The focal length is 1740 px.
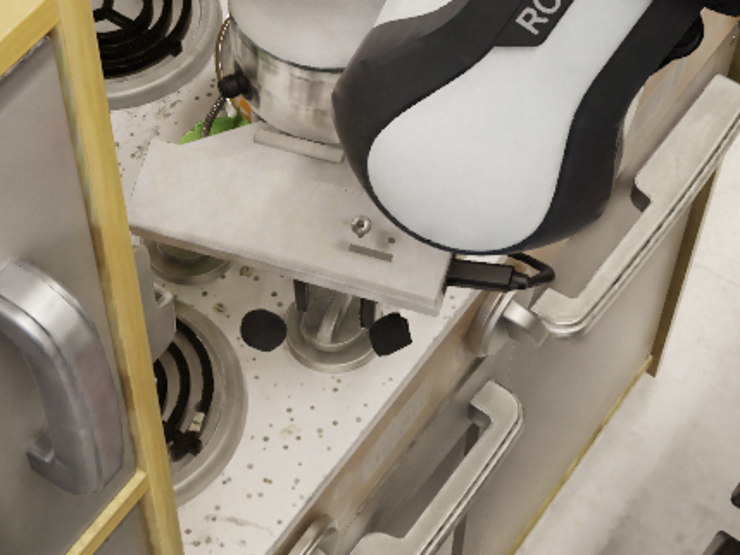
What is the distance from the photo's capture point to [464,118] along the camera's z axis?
55.0 cm

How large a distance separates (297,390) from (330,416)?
2.3 cm

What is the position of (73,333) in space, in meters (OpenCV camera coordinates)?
(-0.084, 0.016, 0.491)

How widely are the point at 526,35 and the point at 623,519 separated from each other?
1.012m

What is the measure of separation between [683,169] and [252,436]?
0.405 metres

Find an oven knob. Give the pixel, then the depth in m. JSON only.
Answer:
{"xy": [511, 311], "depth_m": 0.960}

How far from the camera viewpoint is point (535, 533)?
1.474m

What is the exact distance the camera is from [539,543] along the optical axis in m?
1.469

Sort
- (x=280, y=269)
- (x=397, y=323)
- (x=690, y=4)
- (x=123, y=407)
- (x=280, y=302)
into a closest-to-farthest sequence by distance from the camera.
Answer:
(x=690, y=4) → (x=123, y=407) → (x=280, y=269) → (x=397, y=323) → (x=280, y=302)

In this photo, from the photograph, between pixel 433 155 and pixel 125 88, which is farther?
pixel 125 88

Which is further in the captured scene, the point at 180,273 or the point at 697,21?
the point at 180,273

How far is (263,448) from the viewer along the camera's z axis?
2.855 feet

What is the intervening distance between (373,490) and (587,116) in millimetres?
461

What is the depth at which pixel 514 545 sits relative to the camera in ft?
4.705

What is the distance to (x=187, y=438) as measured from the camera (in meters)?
0.851

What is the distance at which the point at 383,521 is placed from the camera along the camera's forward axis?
1.014m

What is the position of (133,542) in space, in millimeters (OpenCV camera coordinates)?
(-94, 106, 695)

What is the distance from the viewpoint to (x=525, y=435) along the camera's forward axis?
126.0 cm
